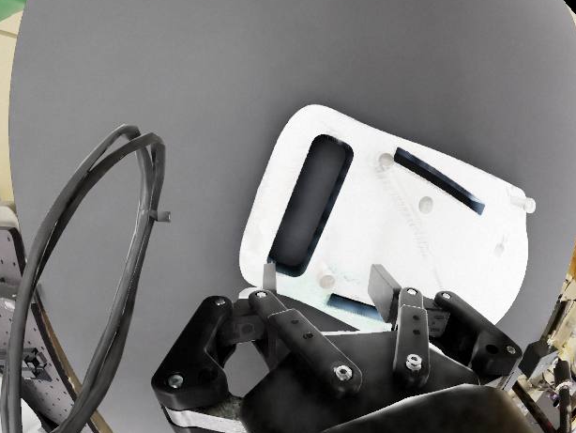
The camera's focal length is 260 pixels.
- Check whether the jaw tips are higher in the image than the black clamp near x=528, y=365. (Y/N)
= Y
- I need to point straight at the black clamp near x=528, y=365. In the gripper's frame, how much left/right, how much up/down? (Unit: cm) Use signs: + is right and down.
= (35.6, 17.4)
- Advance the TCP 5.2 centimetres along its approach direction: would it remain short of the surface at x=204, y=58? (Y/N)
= N
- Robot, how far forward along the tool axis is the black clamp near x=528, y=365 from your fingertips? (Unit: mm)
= 7
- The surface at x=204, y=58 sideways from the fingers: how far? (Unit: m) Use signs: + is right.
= -0.079
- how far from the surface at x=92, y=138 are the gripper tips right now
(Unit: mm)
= 204
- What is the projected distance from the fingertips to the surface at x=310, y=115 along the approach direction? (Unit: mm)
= 9
